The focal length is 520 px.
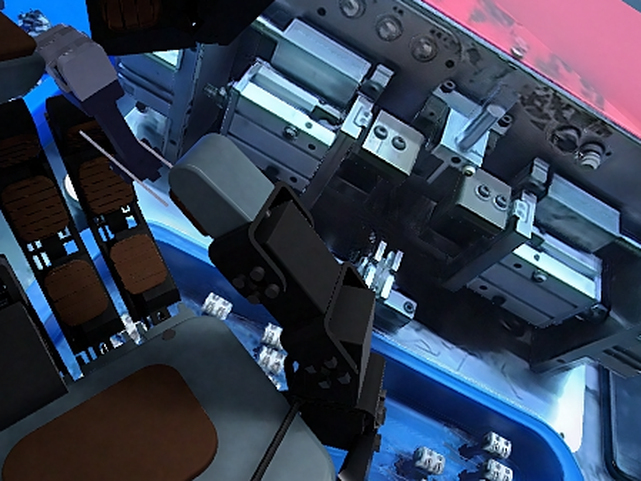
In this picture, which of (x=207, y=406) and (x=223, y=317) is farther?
(x=223, y=317)

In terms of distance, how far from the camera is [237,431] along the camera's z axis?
0.179 metres

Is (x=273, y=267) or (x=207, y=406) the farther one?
(x=207, y=406)

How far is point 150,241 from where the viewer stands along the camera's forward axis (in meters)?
0.226

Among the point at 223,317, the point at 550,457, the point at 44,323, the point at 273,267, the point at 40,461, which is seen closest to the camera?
the point at 273,267

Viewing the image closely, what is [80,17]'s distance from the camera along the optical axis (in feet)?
1.612

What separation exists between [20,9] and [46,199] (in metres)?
0.378

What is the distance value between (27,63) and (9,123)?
0.173ft

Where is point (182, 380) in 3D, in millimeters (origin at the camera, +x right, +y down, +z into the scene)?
(-48, 48, 189)

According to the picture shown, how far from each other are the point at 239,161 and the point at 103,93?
0.040m

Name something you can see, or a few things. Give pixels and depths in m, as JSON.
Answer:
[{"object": "grey component", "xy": [62, 56], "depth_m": 0.128}]

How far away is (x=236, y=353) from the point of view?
201mm

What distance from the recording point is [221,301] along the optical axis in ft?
1.189

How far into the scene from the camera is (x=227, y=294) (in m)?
0.381

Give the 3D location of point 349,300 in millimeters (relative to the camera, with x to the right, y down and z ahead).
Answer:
(10, 20, 177)

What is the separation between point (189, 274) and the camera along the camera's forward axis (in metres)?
0.378

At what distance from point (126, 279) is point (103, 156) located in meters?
0.051

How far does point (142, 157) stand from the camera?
0.538 feet
